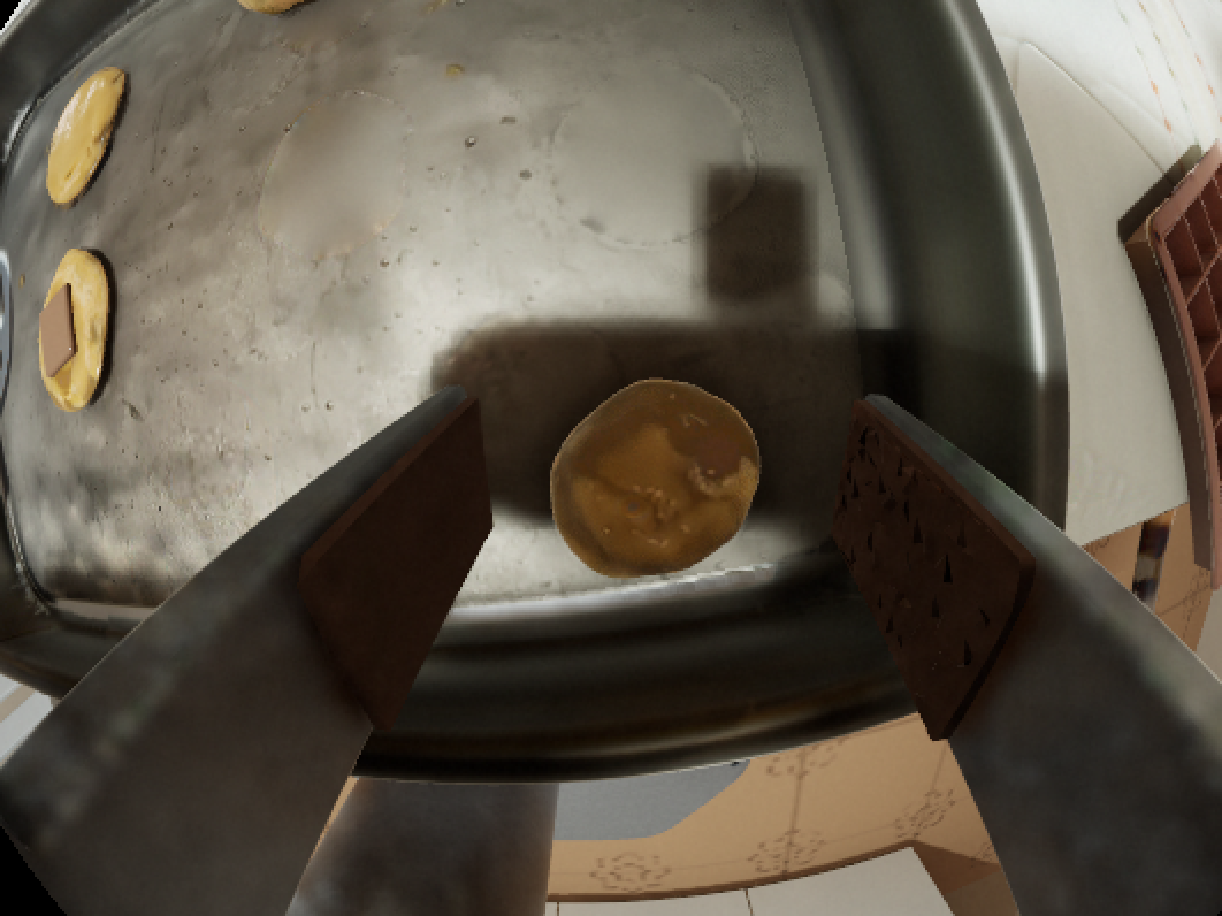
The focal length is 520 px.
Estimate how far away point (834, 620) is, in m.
0.12
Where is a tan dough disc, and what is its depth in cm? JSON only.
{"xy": [72, 367], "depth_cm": 10.5}
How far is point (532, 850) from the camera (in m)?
0.25
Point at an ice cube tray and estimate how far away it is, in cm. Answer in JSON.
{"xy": [1207, 258], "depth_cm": 11.7}
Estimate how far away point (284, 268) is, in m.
0.12
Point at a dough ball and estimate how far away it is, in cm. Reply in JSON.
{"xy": [643, 489], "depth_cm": 9.8}
